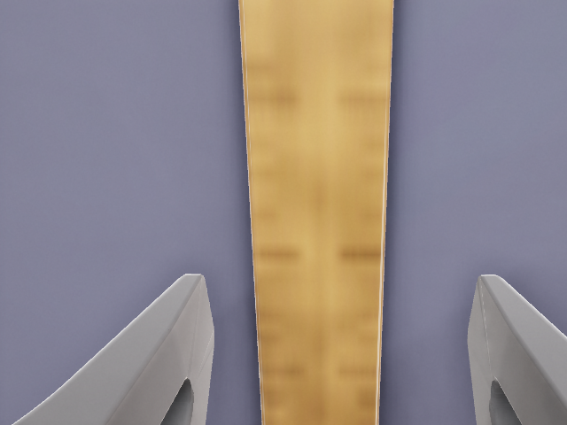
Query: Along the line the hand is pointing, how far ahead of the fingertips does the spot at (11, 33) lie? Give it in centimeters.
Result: 2.8cm
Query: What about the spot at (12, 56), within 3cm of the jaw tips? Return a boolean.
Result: false
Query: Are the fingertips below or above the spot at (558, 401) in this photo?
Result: above
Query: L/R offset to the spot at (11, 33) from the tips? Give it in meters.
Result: left: 0.052m
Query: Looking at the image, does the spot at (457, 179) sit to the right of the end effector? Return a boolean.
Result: true
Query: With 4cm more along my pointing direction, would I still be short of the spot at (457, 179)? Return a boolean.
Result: false
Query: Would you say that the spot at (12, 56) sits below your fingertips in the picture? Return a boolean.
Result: false
